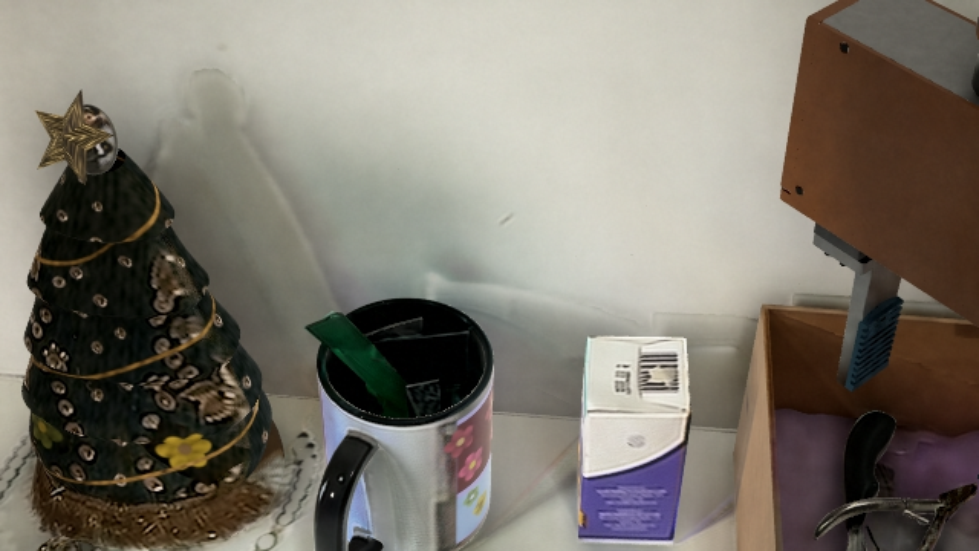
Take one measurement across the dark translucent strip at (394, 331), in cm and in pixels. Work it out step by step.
True size ≈ 2.6 cm
Edges: (367, 337), (422, 326)
Size in pixels = √((422 - 367)² + (337 - 326)²) = 56 px
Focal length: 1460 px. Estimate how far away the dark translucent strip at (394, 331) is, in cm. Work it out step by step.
Depth = focal length · true size / size in pixels = 1460 · 2.6 / 56 = 67.8 cm
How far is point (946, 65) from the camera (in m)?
0.514
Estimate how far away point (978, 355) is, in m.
0.699
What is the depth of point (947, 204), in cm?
52.4
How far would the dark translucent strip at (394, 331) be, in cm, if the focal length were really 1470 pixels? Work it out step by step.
Depth = focal length · true size / size in pixels = 1470 · 2.6 / 56 = 68.2 cm
